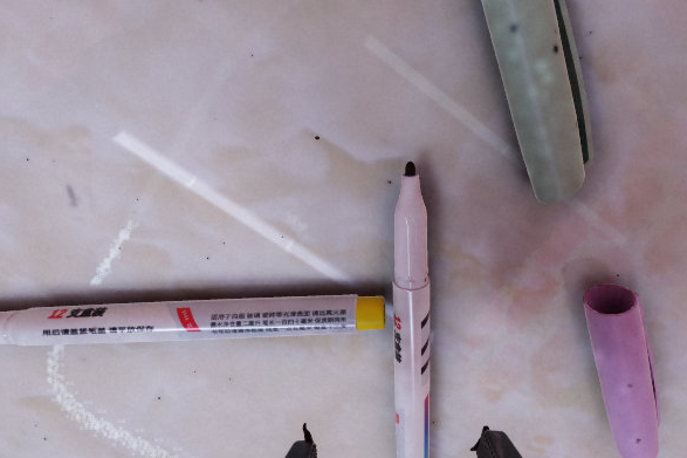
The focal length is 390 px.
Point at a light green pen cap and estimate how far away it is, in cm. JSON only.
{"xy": [560, 115], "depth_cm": 8.3}
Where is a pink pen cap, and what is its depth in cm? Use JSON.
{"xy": [639, 445], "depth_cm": 11.3}
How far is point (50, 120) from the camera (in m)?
0.10
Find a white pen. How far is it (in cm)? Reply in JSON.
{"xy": [412, 226], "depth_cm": 9.6}
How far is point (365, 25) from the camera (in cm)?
9.0
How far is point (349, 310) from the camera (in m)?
0.10
